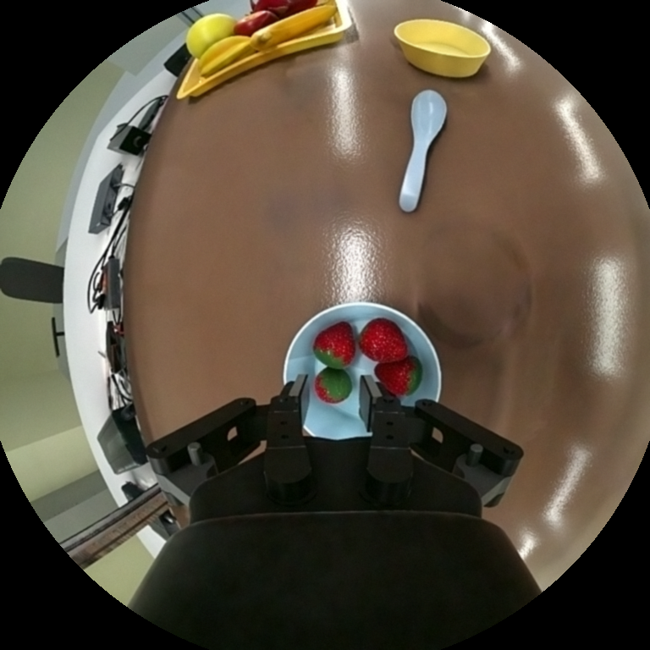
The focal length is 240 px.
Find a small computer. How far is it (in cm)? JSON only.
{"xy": [102, 195], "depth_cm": 33.0}
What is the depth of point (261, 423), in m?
0.102
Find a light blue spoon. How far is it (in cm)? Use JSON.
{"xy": [426, 120], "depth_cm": 16.4}
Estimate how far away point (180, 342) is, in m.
0.278
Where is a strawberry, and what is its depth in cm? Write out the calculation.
Position in the image: (331, 380)
Edge pixels: (314, 385), (352, 385)
Span in the image = 352 - 314 = 38 px
Real span ≈ 3.2 cm
Distance = focal length · real span / span in the image = 240 · 3.2 / 38 = 20.2 cm
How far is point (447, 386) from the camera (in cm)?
18.9
